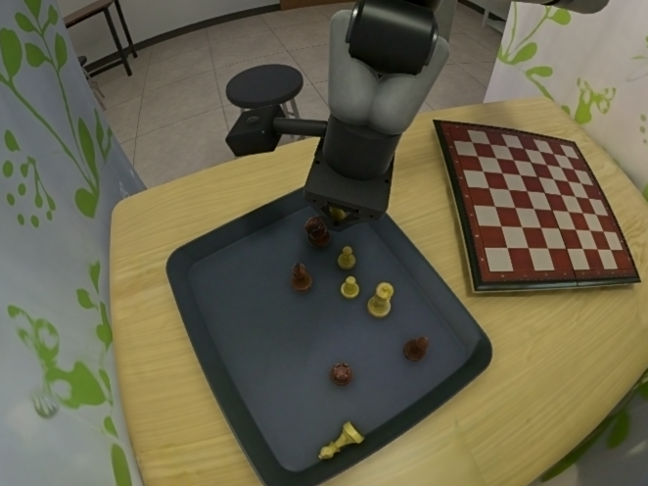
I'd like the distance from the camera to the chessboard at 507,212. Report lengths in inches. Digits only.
16.1

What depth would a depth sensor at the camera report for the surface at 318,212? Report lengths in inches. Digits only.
11.8

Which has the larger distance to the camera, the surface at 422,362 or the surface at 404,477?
surface at 422,362

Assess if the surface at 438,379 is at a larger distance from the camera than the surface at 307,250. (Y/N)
N

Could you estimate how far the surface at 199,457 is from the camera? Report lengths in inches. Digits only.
11.1

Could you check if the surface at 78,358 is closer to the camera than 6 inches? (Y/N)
N

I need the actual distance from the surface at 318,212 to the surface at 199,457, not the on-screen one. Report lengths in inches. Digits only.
11.6

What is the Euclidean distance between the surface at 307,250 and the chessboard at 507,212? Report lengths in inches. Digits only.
11.3

